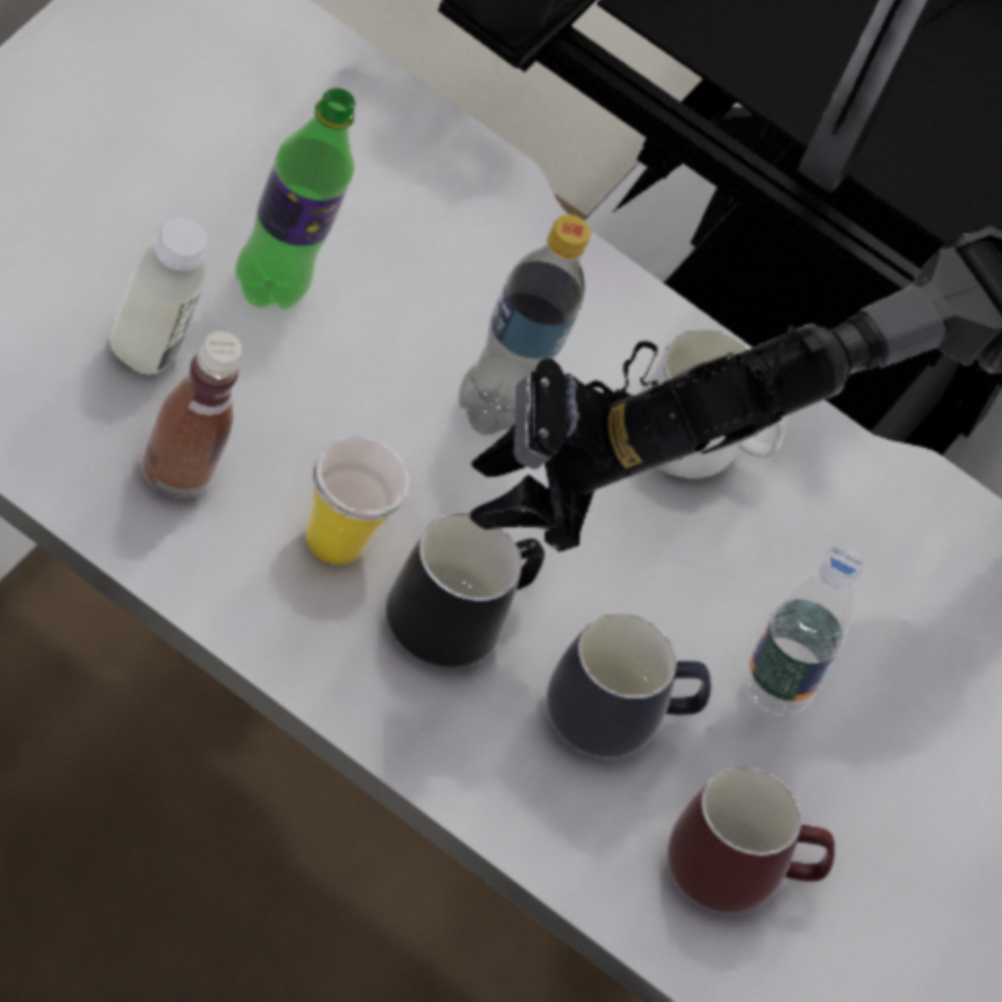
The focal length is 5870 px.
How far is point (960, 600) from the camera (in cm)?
472.0
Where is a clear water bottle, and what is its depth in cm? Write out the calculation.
Location: (777, 660)
Endpoints: (766, 625), (832, 662)
Size in the image = sqrt((832 - 766)**2 + (662 - 625)**2) = 76 px
Physical size ~ 5.8 cm
Depth = focal length * physical size / size in the image = 5870 * 5.8 / 76 = 448.0 cm
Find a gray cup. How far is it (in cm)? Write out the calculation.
Location: (608, 676)
Endpoints: (577, 748), (668, 638)
Size in the image = sqrt((668 - 577)**2 + (748 - 638)**2) = 143 px
Physical size ~ 11.1 cm
Depth = focal length * physical size / size in the image = 5870 * 11.1 / 143 = 455.6 cm
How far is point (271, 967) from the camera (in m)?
5.197
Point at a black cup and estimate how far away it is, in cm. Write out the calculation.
Location: (485, 572)
Endpoints: (407, 558), (507, 617)
Size in the image = sqrt((507 - 407)**2 + (617 - 558)**2) = 116 px
Physical size ~ 9.1 cm
Depth = focal length * physical size / size in the image = 5870 * 9.1 / 116 = 460.5 cm
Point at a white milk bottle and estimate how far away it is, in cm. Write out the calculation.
Location: (148, 327)
Endpoints: (124, 299), (190, 322)
Size in the image = sqrt((190 - 124)**2 + (322 - 299)**2) = 70 px
Physical size ~ 5.6 cm
Depth = focal length * physical size / size in the image = 5870 * 5.6 / 70 = 469.6 cm
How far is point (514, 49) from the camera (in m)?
4.904
